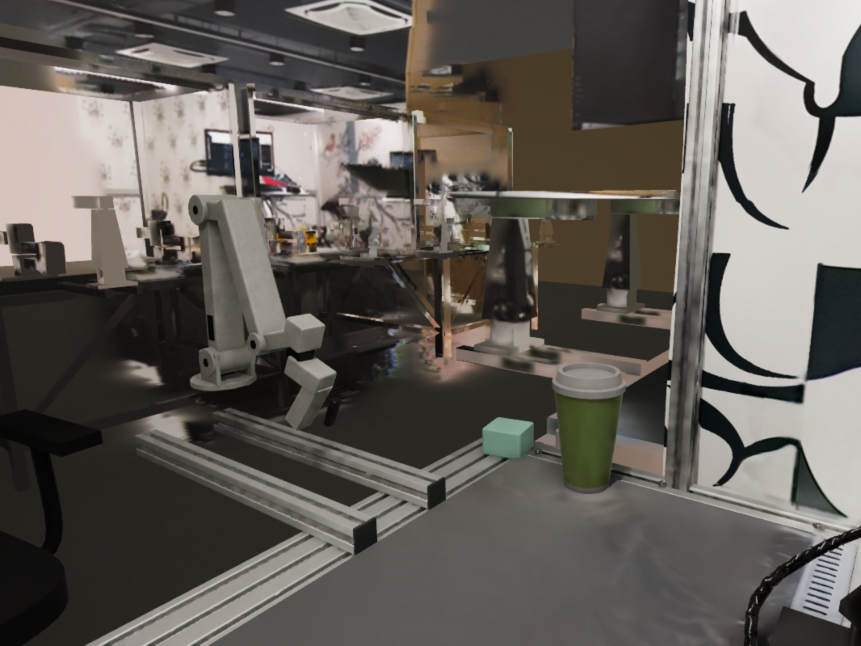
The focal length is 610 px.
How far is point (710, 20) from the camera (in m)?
0.674
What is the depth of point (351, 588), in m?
0.566
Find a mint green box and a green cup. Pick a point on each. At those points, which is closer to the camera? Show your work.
Mint green box: pixel (507, 432), depth ≈ 85.5 cm
Green cup: pixel (586, 385), depth ≈ 71.2 cm
Comparison: 71.2 < 85.5
Closer: green cup
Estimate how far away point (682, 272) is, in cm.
72.5
